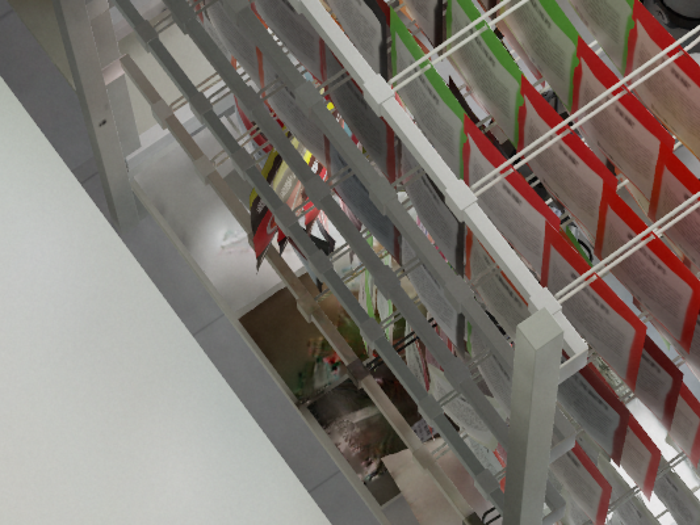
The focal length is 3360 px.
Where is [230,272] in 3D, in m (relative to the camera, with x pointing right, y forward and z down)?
(-0.171, 4.817, 0.014)

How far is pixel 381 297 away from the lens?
14.897ft

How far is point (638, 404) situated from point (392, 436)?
0.350 m

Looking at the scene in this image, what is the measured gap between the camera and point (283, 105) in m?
4.059

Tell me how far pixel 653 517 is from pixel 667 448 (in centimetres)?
63.3

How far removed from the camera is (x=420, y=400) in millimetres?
4097

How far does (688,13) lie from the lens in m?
4.648

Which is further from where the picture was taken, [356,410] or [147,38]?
[356,410]

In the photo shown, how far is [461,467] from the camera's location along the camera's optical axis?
4.631m

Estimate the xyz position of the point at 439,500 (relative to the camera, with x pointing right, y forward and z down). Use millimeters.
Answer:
(122, 4609, 327)

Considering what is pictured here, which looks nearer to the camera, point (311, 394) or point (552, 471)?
point (552, 471)

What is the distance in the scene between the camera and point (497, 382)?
393.6cm

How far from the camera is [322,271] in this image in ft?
13.630

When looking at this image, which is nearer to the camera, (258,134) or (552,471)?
(552,471)

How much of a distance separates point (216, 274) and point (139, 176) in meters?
0.193

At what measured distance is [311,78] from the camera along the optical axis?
461.2cm

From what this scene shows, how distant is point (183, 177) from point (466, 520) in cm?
79.8

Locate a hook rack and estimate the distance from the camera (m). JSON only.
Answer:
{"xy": [244, 163], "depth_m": 4.203}
